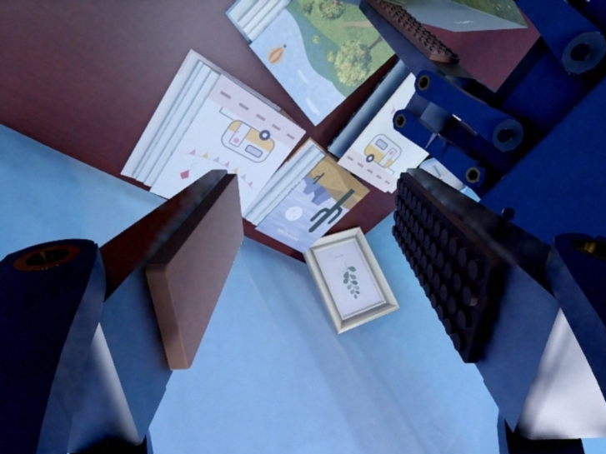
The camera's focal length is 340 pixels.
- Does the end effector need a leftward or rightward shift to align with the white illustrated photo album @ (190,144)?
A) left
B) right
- A)
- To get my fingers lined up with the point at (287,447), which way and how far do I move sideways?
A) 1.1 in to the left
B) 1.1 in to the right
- A)
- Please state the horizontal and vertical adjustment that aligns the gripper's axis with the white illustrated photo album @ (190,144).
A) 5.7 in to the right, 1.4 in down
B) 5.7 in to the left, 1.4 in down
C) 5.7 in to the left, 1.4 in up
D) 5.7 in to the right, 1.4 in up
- B)
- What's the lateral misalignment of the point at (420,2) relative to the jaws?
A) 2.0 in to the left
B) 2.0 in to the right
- B)
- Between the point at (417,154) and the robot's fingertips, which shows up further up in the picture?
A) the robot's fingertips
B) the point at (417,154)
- B)
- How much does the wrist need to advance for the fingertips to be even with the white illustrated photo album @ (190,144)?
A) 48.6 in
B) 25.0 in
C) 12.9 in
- C)
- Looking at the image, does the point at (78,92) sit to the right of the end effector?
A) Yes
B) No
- B)
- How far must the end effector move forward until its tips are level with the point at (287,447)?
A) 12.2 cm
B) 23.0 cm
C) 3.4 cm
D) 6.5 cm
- A)
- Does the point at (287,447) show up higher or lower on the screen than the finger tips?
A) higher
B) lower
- B)
